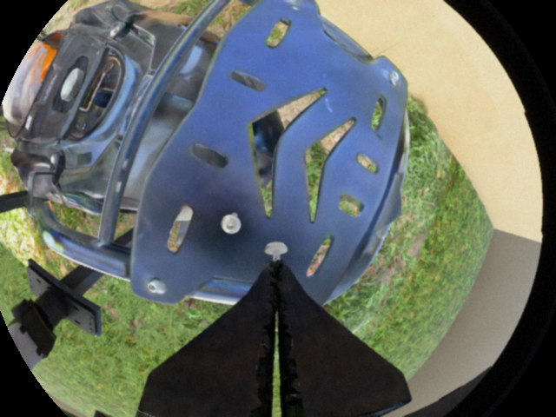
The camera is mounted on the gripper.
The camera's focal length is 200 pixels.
How much distance lies between point (199, 18) and the screw @ (274, 250), point to point?
(A) 8.9 centimeters
(B) 17.4 centimeters
B
How much distance lies between point (396, 214) and point (162, 88), point to point?
(A) 14.6 centimeters
(B) 20.9 centimeters
B
How much distance lies between point (126, 170) and point (327, 115), point to point?
(A) 14.4 centimeters
(B) 10.0 centimeters
(C) 20.7 centimeters
A
How much distance lies between point (314, 76) and point (383, 152), point to point?
(A) 2.0 centimeters
(B) 7.9 centimeters
(C) 4.0 centimeters
B
